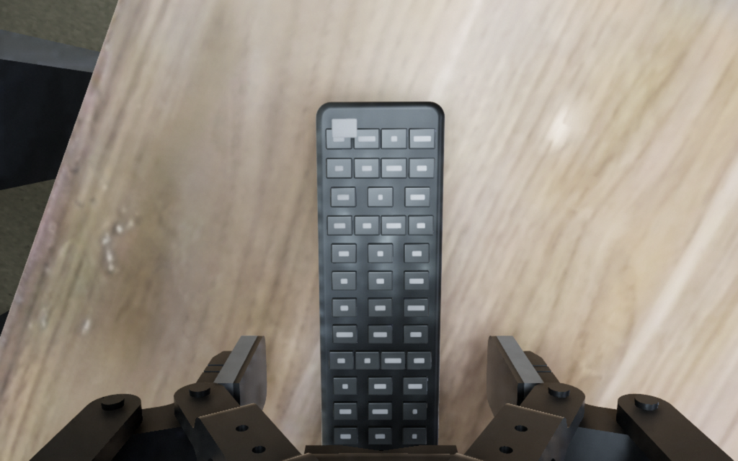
**Question:** How far the fingers are from the black tv remote at pixel (361, 197)?
**Answer:** The fingertips are 2.1 in from the black tv remote at pixel (361, 197).

**Question:** Is the spot at pixel (331, 45) at a distance of less than 2 in from the tips of the gripper fingers? Reply YES or NO.
**Answer:** NO.

**Question:** How far would my fingertips travel in a straight line to get to the spot at pixel (735, 27)?
**Answer:** It's 6.4 in.

**Question:** For a student exercise: find the displacement, in the gripper frame, from the fingertips to the spot at pixel (405, 441).
**Answer:** Move the gripper 0.4 in right, 1.4 in down and 0.5 in forward.

